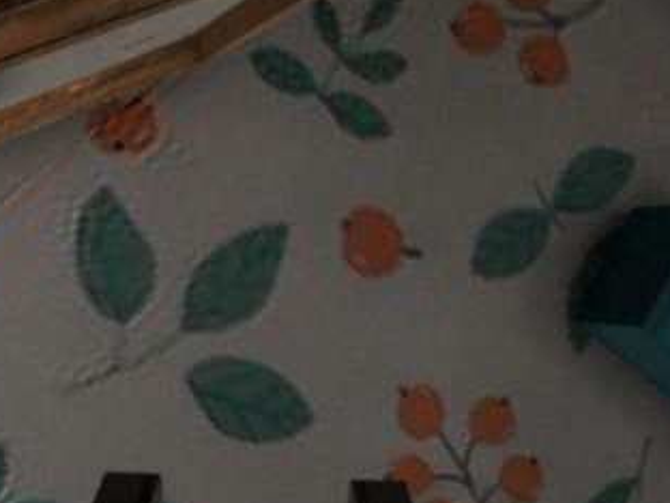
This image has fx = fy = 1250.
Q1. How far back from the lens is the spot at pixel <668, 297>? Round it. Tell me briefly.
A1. 44 centimetres from the camera.

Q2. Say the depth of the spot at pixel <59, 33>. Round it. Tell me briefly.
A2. I'd estimate 19 centimetres.

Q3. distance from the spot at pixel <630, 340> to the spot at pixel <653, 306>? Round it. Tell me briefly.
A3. Approximately 2 centimetres.

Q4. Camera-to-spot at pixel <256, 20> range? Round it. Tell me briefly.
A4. Around 35 centimetres.

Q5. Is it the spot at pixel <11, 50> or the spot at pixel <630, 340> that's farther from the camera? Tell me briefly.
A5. The more distant is the spot at pixel <630, 340>.

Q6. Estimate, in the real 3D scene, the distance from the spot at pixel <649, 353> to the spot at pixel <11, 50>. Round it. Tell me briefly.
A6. About 32 centimetres, straight-line.

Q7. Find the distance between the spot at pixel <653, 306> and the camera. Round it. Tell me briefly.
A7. It's roughly 43 centimetres from the lens.

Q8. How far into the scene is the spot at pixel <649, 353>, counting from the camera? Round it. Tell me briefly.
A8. Roughly 45 centimetres from the viewpoint.

